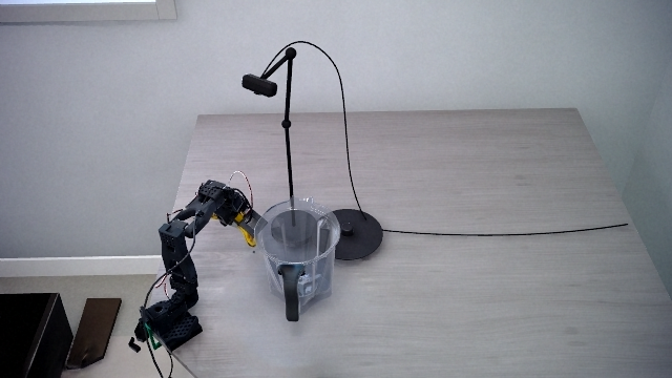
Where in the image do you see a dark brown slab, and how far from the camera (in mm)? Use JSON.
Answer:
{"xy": [87, 335], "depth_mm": 2362}

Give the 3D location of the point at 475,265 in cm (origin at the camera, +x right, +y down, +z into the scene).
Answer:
(33.2, 18.2, 162.2)

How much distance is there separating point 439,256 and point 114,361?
4.164ft

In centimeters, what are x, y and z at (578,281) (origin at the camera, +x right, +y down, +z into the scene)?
(56.2, 21.6, 157.9)

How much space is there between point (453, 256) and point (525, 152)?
0.48 m

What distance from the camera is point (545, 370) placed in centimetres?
140.2

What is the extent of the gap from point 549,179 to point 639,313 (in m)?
0.47

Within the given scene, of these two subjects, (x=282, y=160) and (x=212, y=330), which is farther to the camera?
(x=282, y=160)

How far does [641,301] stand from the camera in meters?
1.53

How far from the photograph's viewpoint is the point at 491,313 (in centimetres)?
151.3

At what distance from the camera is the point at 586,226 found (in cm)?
171.6

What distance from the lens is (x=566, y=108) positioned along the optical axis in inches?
82.81

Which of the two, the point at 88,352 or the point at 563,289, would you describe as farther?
the point at 88,352

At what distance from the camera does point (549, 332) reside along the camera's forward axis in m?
1.47

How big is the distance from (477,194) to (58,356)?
145.8cm

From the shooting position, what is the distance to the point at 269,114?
209.8 centimetres

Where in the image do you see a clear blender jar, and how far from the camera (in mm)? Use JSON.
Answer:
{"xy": [293, 229], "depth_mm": 1534}

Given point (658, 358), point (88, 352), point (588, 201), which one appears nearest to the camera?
point (658, 358)

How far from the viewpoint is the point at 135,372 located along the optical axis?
2.27 metres
